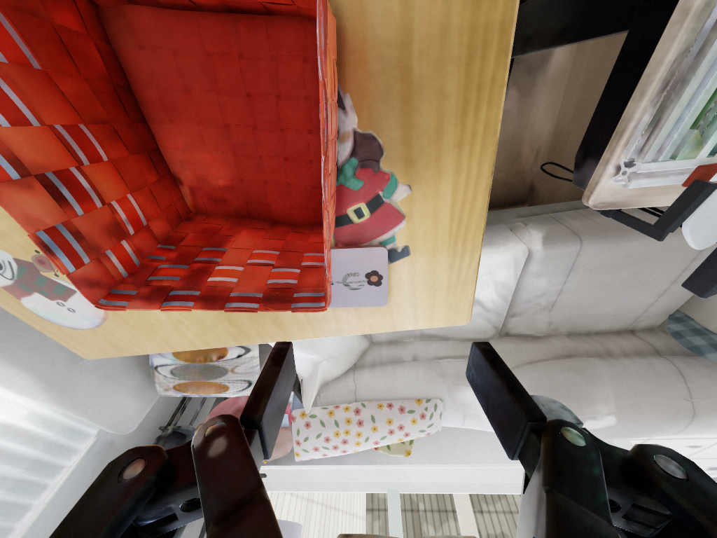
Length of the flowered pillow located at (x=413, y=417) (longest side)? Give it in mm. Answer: 698 mm
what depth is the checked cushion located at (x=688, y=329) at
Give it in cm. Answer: 101.1 cm
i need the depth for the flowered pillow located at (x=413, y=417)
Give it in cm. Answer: 106.9 cm
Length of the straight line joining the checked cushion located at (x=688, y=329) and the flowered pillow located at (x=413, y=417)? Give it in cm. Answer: 124.6 cm
